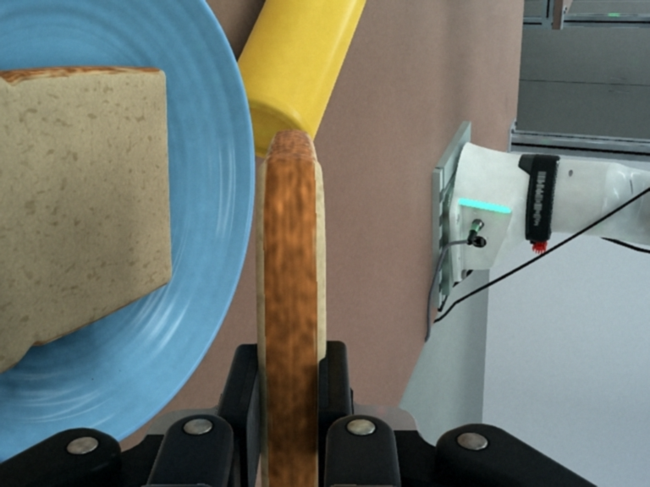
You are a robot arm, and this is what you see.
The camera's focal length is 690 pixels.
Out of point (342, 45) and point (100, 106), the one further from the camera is point (342, 45).
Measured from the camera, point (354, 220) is 27in away.
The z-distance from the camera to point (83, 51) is 11in.
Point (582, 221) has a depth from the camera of 39in.
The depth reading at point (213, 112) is 13in.
